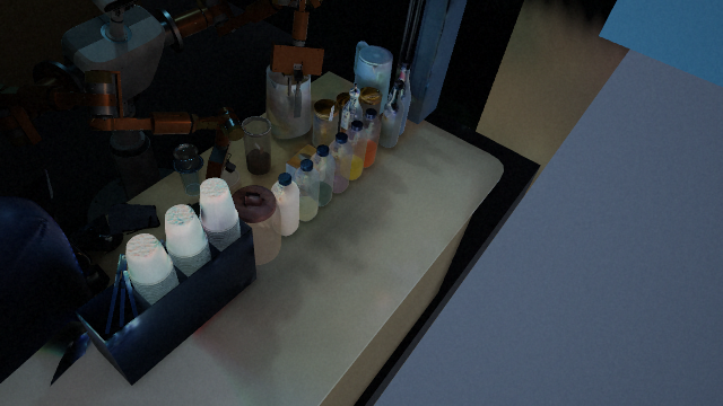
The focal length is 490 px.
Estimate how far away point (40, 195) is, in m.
1.167
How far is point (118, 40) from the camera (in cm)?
158.7
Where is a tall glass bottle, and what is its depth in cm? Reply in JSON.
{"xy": [389, 123], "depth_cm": 178.6}
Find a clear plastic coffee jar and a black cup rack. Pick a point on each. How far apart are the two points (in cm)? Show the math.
Clear plastic coffee jar: at (253, 147), depth: about 160.7 cm
Black cup rack: at (181, 320), depth: about 122.7 cm
Offset across the image: about 48.9 cm
Depth offset = 160.7 - 122.7 = 38.0 cm
Straight-line distance = sqrt(offset across the image^2 + depth offset^2) = sqrt(48.9^2 + 38.0^2) = 61.9 cm
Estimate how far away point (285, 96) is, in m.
1.689
